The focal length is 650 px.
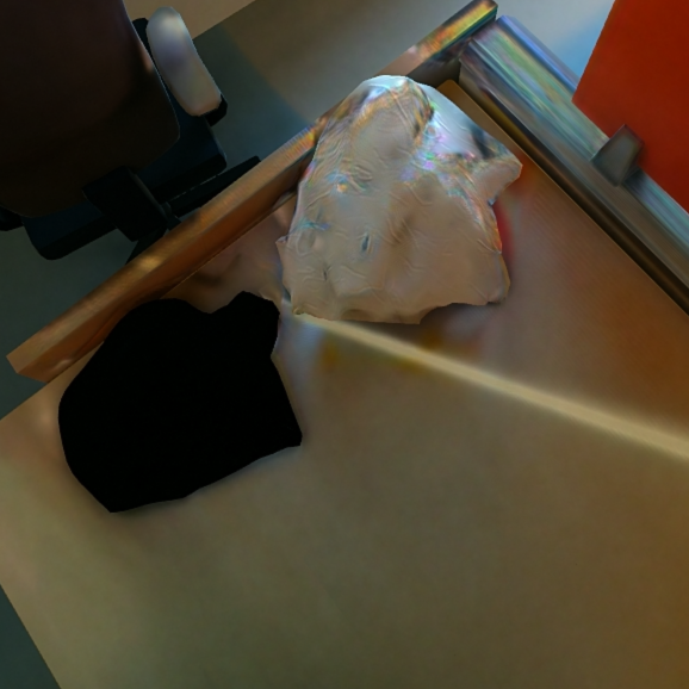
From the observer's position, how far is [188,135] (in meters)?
1.277

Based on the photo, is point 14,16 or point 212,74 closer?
point 14,16

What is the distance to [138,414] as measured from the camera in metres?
0.849

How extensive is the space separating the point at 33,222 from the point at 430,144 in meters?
0.837

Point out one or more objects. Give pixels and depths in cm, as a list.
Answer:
- white plastic bag [357, 236]: 80.7 cm

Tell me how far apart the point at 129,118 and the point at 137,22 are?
0.437 metres

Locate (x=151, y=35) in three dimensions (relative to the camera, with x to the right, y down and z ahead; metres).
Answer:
(-0.333, -0.534, 1.122)

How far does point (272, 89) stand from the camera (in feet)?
6.056

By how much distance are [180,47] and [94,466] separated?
0.714 m

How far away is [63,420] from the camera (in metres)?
0.885

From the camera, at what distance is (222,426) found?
2.719 ft

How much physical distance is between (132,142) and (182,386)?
50.3 centimetres

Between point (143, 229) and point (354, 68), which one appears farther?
point (354, 68)

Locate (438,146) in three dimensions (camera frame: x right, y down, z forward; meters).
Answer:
(0.118, -0.250, 0.821)

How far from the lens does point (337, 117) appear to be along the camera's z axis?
0.848 meters

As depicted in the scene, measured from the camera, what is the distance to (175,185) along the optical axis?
127.9 centimetres

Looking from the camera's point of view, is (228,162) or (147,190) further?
(228,162)

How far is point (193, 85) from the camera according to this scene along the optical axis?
1.091 meters
